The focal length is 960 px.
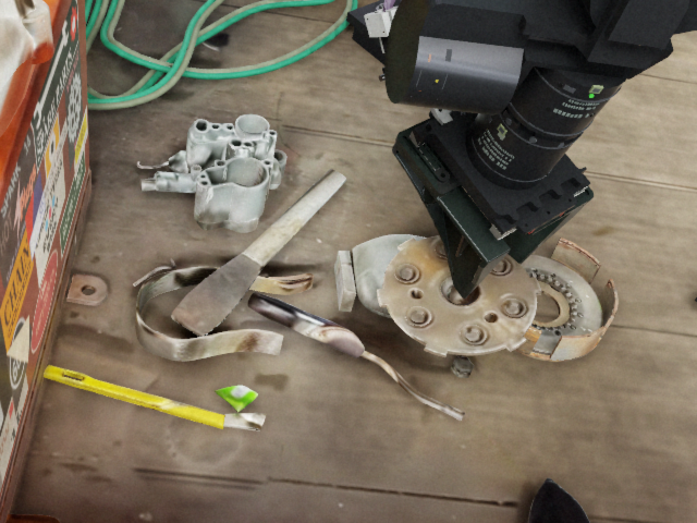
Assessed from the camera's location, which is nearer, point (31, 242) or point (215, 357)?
point (31, 242)

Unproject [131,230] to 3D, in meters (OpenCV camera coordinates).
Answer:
(-0.180, -0.026, 0.796)

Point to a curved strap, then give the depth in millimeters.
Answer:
(239,339), 722 millimeters

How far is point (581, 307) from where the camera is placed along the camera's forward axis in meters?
0.820

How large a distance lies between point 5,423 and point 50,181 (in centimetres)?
15.9

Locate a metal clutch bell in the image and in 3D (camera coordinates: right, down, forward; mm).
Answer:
(565, 353), at (175, 74, 776)

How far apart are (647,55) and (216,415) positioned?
38.3 centimetres

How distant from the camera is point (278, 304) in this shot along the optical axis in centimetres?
75.1

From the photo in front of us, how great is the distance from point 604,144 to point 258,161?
0.393 metres

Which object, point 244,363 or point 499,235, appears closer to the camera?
point 499,235

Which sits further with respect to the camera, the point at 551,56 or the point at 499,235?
the point at 499,235

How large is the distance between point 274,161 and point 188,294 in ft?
0.537

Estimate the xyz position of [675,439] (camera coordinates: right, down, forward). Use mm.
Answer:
(257, 140, 756)

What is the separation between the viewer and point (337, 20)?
1.053 m

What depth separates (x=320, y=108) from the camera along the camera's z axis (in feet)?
3.107

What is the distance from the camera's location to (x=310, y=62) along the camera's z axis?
3.260ft

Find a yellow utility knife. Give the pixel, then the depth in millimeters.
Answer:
(249, 418), 693 millimeters

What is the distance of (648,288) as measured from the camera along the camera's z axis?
0.864 meters

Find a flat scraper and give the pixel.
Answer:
[248, 264]

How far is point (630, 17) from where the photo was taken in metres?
0.459

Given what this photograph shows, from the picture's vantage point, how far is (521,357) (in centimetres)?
78.2

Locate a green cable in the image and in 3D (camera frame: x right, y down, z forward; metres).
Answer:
(171,77), at (-0.168, -0.174, 0.913)
